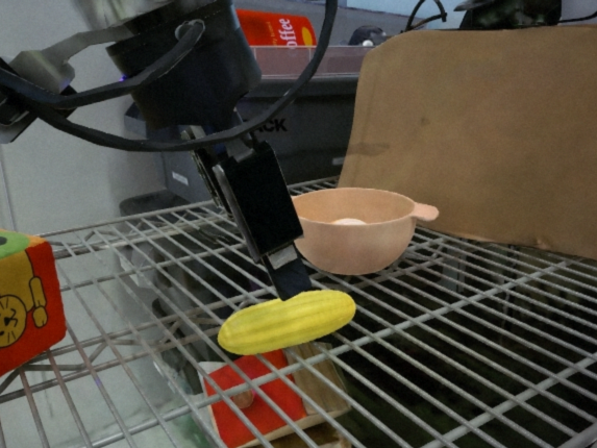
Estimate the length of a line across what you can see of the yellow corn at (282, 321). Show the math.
Real size ≈ 9.8 cm
Opposite edges: (217, 338), (355, 304)
Size in pixels = √((355 − 217)² + (338 − 304)²) = 142 px
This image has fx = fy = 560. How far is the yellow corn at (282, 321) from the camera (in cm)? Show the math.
Distance from the camera = focal length × real size ÷ size in pixels = 560 × 9.8 ÷ 142 = 38.6 cm
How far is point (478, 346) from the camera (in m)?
1.01
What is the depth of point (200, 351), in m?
1.09
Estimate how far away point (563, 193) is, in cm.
51.1
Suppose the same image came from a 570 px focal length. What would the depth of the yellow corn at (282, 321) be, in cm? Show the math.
Distance from the camera = focal length × real size ÷ size in pixels = 570 × 9.8 ÷ 142 = 39.3 cm
